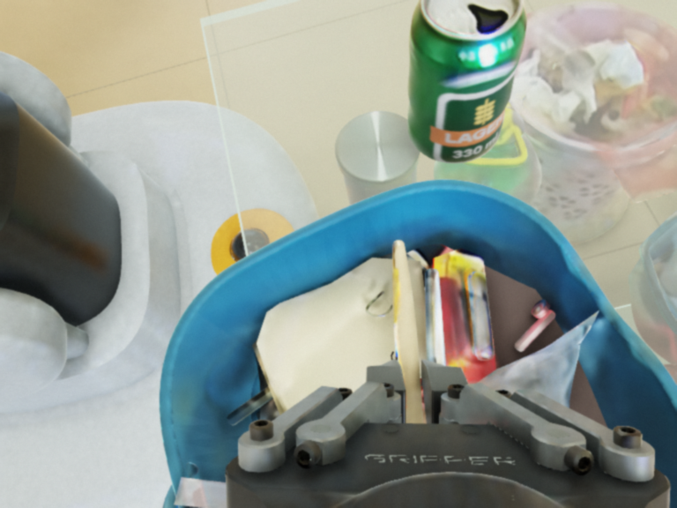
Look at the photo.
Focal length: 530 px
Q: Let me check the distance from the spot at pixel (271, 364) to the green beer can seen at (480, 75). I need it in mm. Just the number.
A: 197
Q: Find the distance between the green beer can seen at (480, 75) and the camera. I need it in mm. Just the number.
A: 297
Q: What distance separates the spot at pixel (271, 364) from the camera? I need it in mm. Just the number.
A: 289
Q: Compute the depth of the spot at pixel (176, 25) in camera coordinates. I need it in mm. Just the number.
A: 1098
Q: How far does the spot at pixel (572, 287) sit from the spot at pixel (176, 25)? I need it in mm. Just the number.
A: 1065
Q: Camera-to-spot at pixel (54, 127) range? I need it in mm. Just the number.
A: 474
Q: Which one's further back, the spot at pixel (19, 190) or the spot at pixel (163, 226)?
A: spot at pixel (163, 226)
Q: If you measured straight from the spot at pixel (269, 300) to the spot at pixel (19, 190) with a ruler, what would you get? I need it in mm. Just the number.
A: 207
